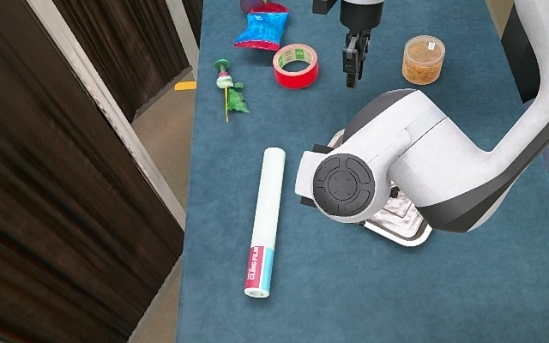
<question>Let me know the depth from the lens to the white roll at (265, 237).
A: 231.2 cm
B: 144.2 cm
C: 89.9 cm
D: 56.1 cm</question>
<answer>C</answer>
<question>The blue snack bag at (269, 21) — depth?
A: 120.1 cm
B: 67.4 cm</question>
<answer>A</answer>
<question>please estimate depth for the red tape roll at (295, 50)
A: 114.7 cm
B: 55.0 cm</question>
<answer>A</answer>
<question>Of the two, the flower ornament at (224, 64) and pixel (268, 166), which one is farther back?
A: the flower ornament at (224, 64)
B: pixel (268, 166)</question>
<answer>A</answer>
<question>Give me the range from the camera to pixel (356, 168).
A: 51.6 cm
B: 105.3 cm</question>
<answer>A</answer>
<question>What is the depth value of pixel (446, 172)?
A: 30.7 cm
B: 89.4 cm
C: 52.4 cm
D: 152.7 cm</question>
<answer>C</answer>
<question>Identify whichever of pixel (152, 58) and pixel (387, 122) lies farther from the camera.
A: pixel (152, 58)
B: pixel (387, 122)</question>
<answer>A</answer>
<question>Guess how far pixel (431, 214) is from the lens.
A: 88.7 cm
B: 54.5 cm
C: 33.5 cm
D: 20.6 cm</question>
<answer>B</answer>
